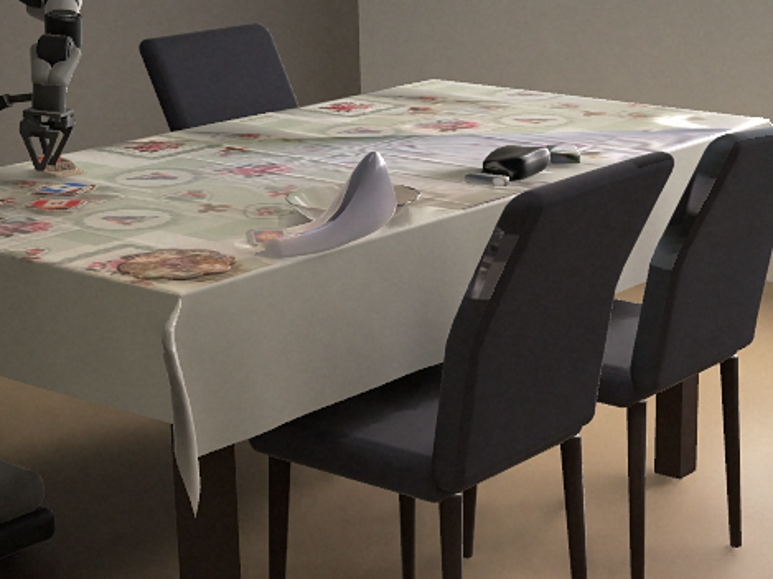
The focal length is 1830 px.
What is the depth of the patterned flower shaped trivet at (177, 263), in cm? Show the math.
Actual size ≈ 17.4 cm
Edge pixels: (118, 263), (232, 263)
Size in pixels = 232 - 118 = 114 px
Depth = focal length * actual size / size in pixels = 1830 * 17.4 / 114 = 279.3 cm
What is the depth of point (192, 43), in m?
4.324
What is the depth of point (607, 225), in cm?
292.6
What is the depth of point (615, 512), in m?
3.967
